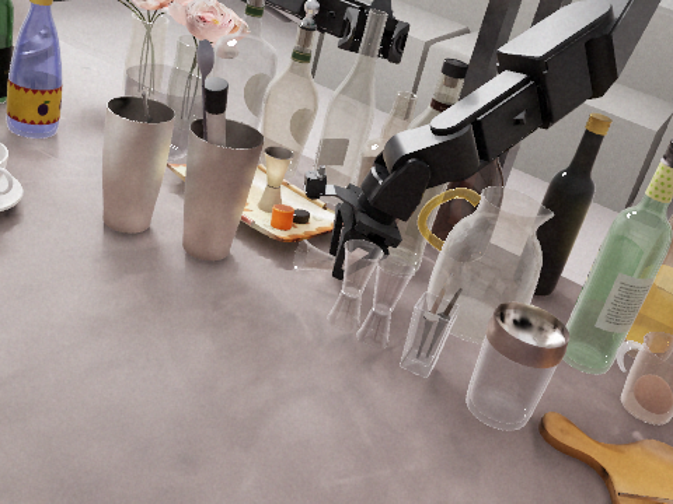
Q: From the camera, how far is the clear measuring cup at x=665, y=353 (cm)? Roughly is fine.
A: roughly 106 centimetres
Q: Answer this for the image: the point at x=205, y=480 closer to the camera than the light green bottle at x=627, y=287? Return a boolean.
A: true
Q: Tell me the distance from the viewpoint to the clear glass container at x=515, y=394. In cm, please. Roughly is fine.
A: roughly 93 centimetres
